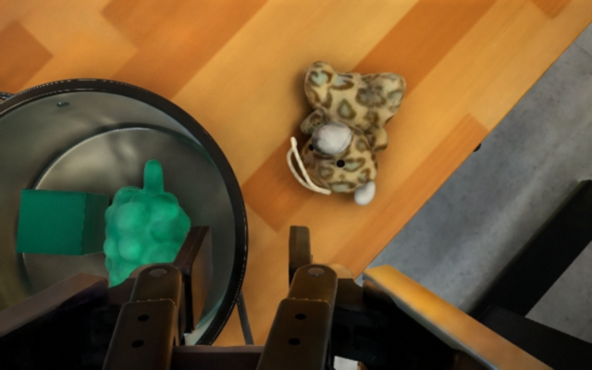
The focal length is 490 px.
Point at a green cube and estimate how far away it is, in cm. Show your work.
Position in the image: (78, 221)
Endpoints: (60, 254), (64, 190)
Size in pixels = sqrt((64 - 60)^2 + (254 - 190)^2) = 64 px
Physical size: about 2.9 cm
Depth = focal length * physical size / size in pixels = 490 * 2.9 / 64 = 22.2 cm
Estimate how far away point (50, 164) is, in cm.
25.5
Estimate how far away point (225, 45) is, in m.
0.263
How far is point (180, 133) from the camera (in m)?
0.254
